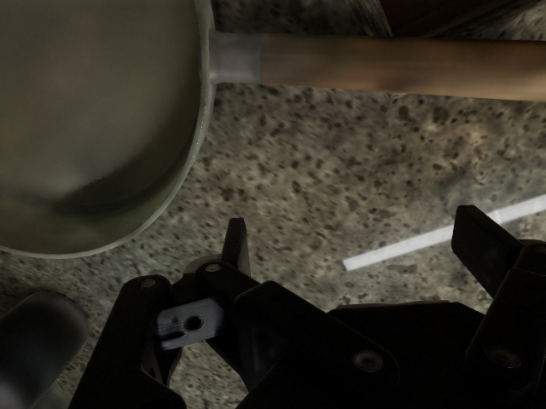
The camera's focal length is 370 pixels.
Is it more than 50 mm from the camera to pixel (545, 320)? Yes.
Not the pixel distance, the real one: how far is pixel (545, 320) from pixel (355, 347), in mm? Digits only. 41
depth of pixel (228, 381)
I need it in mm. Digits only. 368
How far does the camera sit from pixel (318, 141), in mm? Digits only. 257
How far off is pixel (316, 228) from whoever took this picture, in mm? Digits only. 284
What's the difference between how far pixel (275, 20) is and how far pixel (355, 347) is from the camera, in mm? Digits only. 160
